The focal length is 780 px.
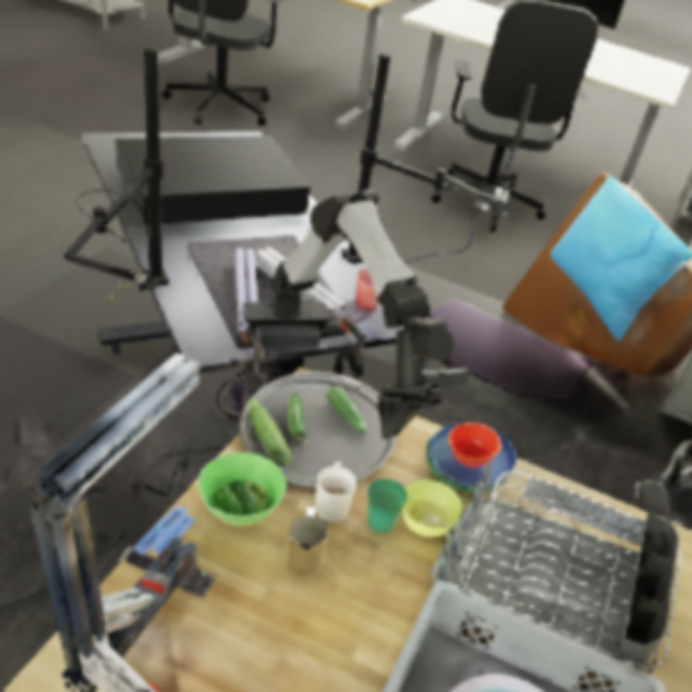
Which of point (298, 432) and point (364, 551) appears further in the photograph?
point (298, 432)

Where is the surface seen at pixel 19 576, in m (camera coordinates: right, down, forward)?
(-0.885, 0.630, 2.164)

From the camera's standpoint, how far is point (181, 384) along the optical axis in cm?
108.4

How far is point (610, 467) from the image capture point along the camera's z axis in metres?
2.809

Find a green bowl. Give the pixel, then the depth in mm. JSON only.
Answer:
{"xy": [254, 467], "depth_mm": 1509}

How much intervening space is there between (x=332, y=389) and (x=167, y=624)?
631 mm

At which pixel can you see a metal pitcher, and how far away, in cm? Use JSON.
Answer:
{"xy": [314, 540], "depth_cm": 141.8}

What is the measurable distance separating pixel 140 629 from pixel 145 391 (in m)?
0.440

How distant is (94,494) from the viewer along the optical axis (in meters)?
2.418

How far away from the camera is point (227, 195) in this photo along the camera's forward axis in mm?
2265

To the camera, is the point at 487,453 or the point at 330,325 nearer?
the point at 487,453

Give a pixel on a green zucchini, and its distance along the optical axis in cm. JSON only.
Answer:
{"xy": [261, 423], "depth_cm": 161.0}

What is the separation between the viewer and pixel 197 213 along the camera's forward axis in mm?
2263

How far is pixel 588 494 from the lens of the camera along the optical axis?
1626 mm

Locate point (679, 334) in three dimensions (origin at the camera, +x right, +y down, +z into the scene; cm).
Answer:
(127.0, -4.5, 290.2)

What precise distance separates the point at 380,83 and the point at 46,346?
5.424 feet

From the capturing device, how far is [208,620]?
1286 millimetres

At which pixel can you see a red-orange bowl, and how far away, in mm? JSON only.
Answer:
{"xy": [480, 451], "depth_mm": 1650}

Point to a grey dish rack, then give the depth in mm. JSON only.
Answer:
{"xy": [576, 508], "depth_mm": 1472}

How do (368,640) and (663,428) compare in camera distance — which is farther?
(663,428)

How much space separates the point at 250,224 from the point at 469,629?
1.396 m

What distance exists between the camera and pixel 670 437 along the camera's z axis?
2989 millimetres
